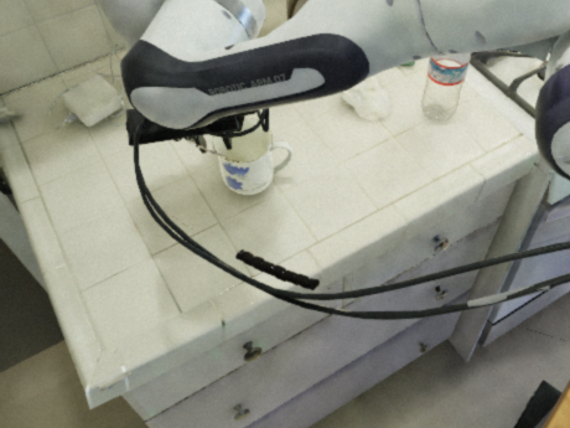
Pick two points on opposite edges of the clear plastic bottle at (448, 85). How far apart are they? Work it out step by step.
Real size ≈ 5.7 cm
Opposite edges: (426, 81), (461, 88)
Size in the image = √((461 − 426)² + (88 − 81)²) = 36 px
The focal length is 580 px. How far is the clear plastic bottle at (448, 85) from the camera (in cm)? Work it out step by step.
Distance from the camera = focal length × real size ÷ size in the image = 580 × 5.7 ÷ 36 = 91.8 cm
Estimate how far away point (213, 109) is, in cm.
54.1
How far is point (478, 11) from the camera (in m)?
0.402
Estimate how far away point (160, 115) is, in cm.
55.6
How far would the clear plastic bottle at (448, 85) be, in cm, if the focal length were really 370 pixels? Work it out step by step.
Distance from the camera = focal length × real size ÷ size in the image = 370 × 5.7 ÷ 36 = 58.6 cm
